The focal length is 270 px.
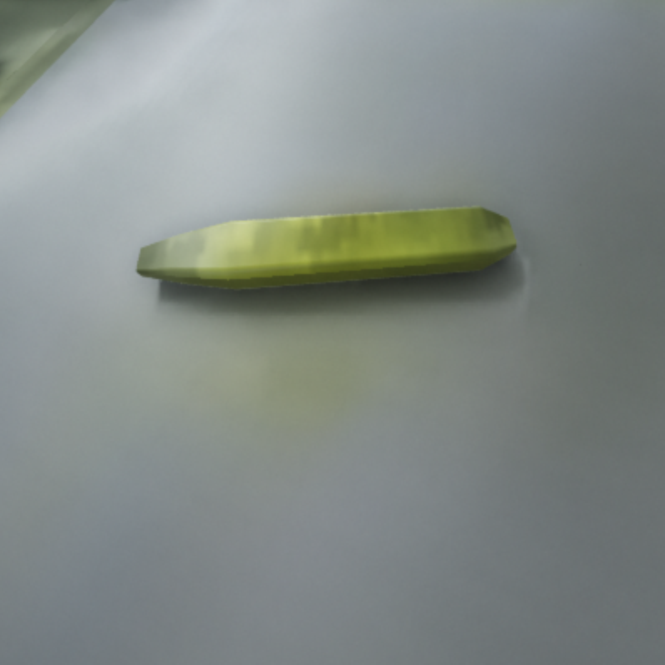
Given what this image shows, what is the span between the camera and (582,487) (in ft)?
0.244

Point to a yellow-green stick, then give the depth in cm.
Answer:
(298, 256), 8.3 cm

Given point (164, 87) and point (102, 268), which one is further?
point (164, 87)

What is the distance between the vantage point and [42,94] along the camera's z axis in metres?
0.130

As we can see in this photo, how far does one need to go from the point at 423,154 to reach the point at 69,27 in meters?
0.229

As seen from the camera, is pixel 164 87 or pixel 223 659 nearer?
pixel 223 659

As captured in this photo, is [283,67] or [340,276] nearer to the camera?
[340,276]

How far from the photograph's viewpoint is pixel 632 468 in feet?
0.248

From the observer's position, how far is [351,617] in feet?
0.220

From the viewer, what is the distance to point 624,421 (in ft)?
0.259

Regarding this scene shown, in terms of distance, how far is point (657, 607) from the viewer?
0.067 meters

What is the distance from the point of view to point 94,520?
0.073m

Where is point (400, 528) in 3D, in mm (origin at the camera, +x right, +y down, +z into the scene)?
(17, 49, 72)

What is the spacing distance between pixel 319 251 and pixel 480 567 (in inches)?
3.61

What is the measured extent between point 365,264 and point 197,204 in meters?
0.075

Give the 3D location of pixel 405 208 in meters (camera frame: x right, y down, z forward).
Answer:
(0.027, -0.048, 0.102)

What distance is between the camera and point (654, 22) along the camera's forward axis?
0.132 meters
